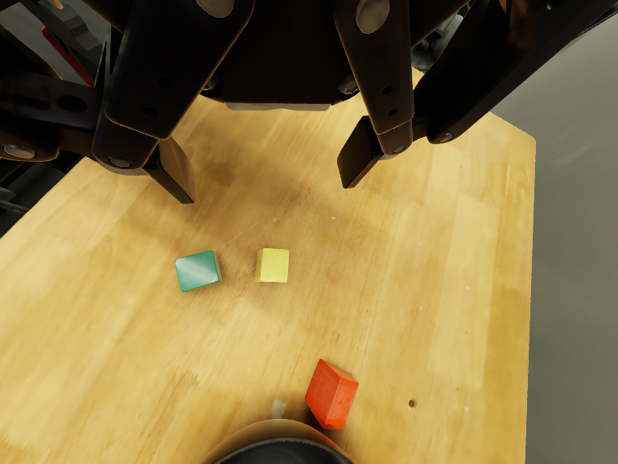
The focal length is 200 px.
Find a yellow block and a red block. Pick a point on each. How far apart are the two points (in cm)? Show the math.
Yellow block: at (276, 267), depth: about 20.2 cm
Red block: at (329, 390), depth: about 18.1 cm
Difference in the image plane: about 12.0 cm
Depth difference = 20.2 - 18.1 = 2.1 cm
Total distance = sqrt(difference in the image plane^2 + depth difference^2) = sqrt(12.0^2 + 2.1^2) = 12.2 cm
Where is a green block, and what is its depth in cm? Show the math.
Position in the image: (202, 269)
Edge pixels: (193, 253), (202, 288)
Apparent size = sqrt((202 - 193)^2 + (288 - 253)^2) = 36 px
Actual size: about 3.4 cm
Distance = focal length * actual size / apparent size = 200 * 3.4 / 36 = 18.9 cm
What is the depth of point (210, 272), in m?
0.192
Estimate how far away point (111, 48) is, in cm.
4.3
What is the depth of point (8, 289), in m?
0.176
